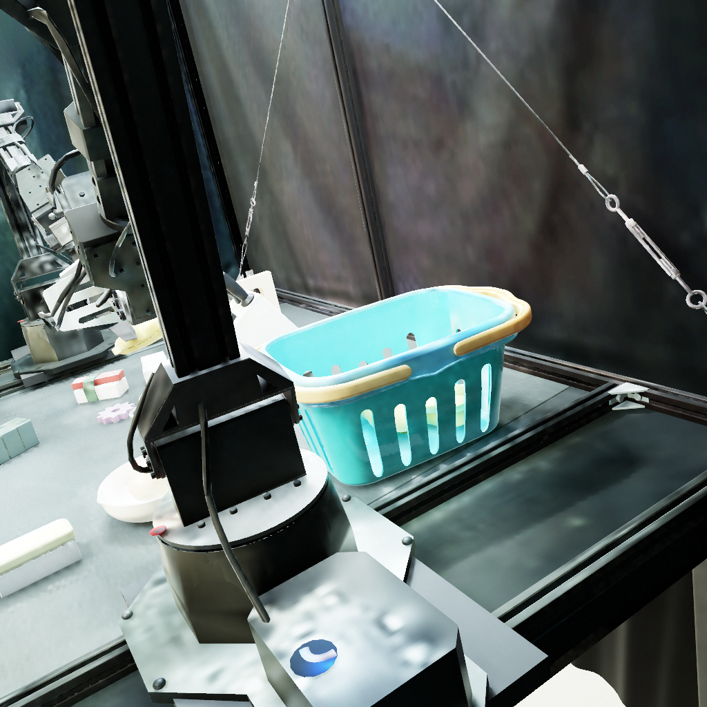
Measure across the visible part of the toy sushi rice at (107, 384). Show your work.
True size ≈ 7.8 cm
Opposite edges: (75, 390), (127, 382)
Size in the image = √((127 − 75)² + (390 − 382)²) = 53 px
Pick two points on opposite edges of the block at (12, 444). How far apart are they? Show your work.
True size ≈ 4.6 cm
Opposite edges: (5, 425), (17, 455)
Size in the image = √((17 − 5)² + (455 − 425)²) = 32 px
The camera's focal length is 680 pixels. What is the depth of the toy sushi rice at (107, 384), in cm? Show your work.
Depth = focal length × true size ÷ size in the image = 680 × 7.8 ÷ 53 = 100.1 cm
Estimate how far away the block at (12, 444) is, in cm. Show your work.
Depth = focal length × true size ÷ size in the image = 680 × 4.6 ÷ 32 = 97.7 cm
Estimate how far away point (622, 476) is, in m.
0.59
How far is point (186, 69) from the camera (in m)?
1.40
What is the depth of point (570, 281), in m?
0.75
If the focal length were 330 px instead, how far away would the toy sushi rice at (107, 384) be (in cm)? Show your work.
Depth = focal length × true size ÷ size in the image = 330 × 7.8 ÷ 53 = 48.6 cm
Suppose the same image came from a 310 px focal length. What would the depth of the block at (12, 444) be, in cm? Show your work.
Depth = focal length × true size ÷ size in the image = 310 × 4.6 ÷ 32 = 44.6 cm
